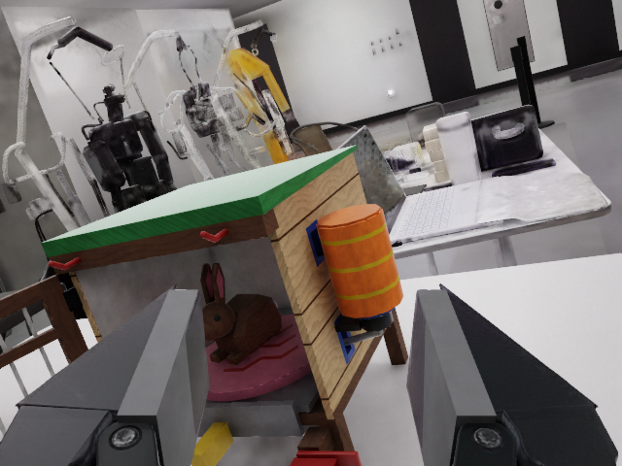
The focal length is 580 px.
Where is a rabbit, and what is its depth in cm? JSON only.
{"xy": [236, 331], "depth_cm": 47.6}
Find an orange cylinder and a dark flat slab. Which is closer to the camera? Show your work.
Orange cylinder: at (354, 226), depth ~ 37.7 cm
Dark flat slab: at (514, 171), depth ~ 151.8 cm
Compare the depths: 37.7 < 151.8
Closer to the camera: orange cylinder
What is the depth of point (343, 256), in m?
0.384
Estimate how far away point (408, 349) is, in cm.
57.5
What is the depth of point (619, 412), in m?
0.401
